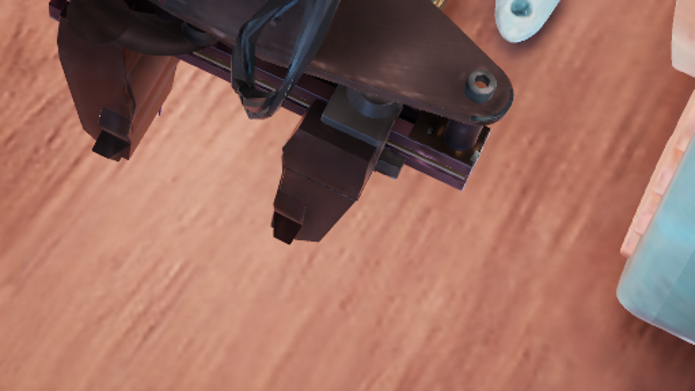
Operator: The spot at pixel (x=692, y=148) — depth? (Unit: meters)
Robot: 0.366
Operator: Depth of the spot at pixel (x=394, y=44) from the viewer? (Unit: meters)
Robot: 0.313
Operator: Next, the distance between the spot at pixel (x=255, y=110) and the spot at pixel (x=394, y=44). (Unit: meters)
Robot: 0.045
